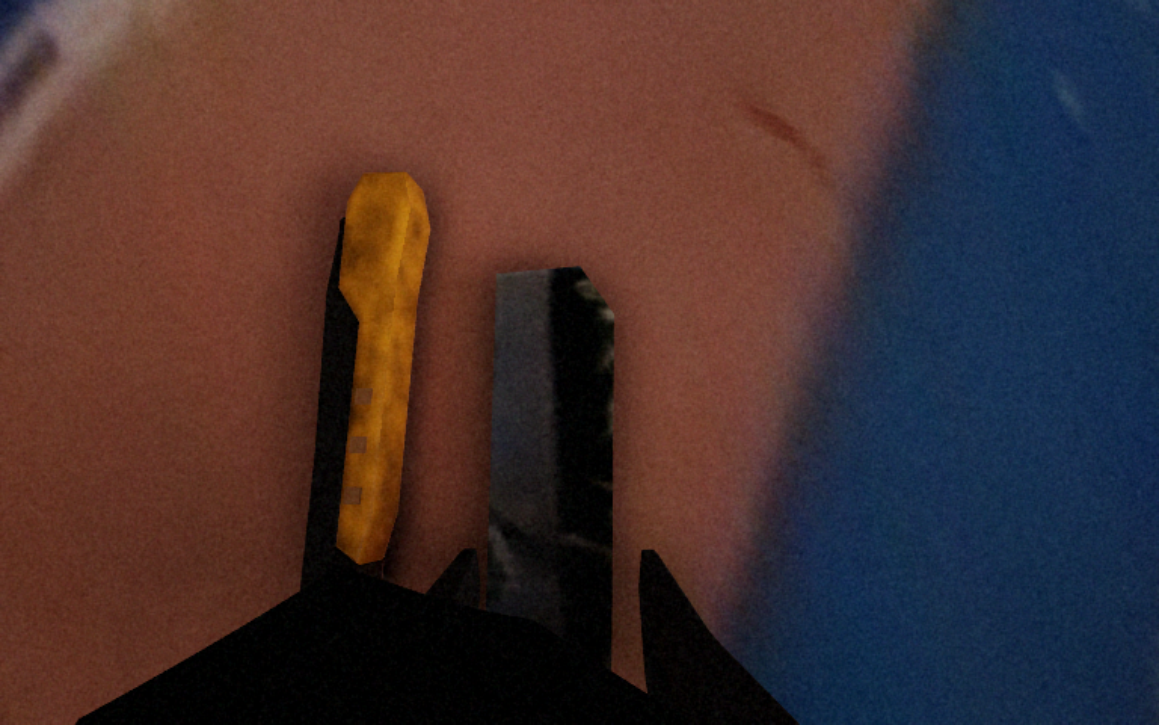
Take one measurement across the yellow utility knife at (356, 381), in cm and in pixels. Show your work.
Real span ≈ 2.2 cm
Edges: (320, 377), (408, 387)
Span in the image = √((408 - 320)² + (387 - 377)²) = 89 px
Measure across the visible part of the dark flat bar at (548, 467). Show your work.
Real span ≈ 3.1 cm
Edges: (490, 467), (612, 468)
Span in the image = √((612 - 490)² + (468 - 467)²) = 122 px
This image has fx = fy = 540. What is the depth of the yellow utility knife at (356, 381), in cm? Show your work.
Depth = focal length × real span / span in the image = 540 × 2.2 / 89 = 13.3 cm
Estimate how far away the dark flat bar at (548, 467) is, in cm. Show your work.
Depth = focal length × real span / span in the image = 540 × 3.1 / 122 = 13.7 cm
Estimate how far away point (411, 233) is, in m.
0.146
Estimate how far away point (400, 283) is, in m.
0.143
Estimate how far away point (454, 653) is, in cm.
1.7
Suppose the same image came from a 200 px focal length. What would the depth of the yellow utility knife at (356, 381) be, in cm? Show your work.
Depth = focal length × real span / span in the image = 200 × 2.2 / 89 = 4.9 cm
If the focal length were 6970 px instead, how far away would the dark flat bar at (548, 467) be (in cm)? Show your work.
Depth = focal length × real span / span in the image = 6970 × 3.1 / 122 = 177.1 cm
